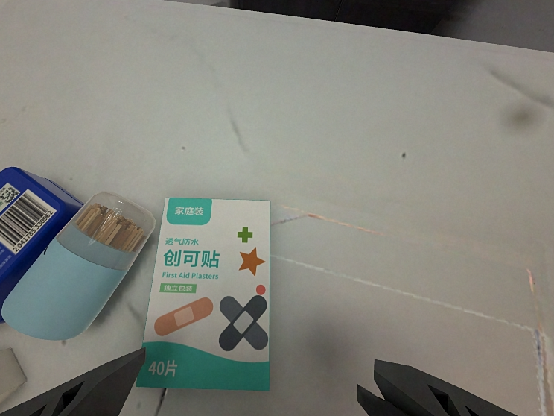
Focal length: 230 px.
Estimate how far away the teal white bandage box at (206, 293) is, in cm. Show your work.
Real size ≈ 6.6 cm
Edge pixels: (150, 292), (270, 295)
Size in the image = sqrt((270 - 150)^2 + (295 - 292)^2) = 120 px
Distance from the camera = focal length * real size / size in the image = 230 * 6.6 / 120 = 12.7 cm
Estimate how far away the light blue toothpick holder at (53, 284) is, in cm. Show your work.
Real size ≈ 4.3 cm
Edge pixels: (28, 269), (95, 316)
Size in the image = sqrt((95 - 28)^2 + (316 - 269)^2) = 82 px
Distance from the camera = focal length * real size / size in the image = 230 * 4.3 / 82 = 12.1 cm
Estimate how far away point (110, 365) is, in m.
0.07
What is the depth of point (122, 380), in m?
0.07
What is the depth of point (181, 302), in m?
0.12
